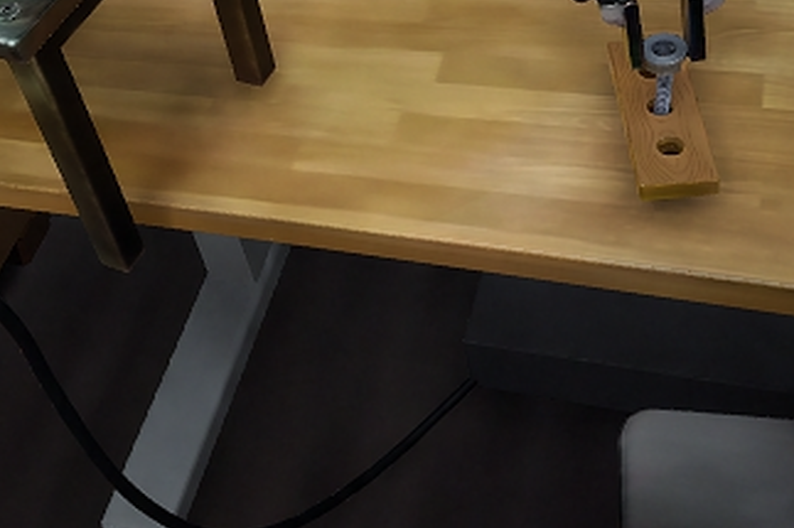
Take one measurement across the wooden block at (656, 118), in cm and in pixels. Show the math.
Real span ≈ 4.2 cm
Endpoints: (624, 126), (700, 109)
Apparent span = √((700 - 624)² + (126 - 109)²) = 78 px
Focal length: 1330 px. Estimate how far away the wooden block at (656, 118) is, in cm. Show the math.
Distance from the camera = focal length · real span / apparent span = 1330 · 4.2 / 78 = 71.6 cm
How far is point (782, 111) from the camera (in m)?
0.74
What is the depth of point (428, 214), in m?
0.74
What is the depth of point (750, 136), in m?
0.73
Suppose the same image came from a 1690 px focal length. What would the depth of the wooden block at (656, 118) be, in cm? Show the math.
Distance from the camera = focal length · real span / apparent span = 1690 · 4.2 / 78 = 91.0 cm
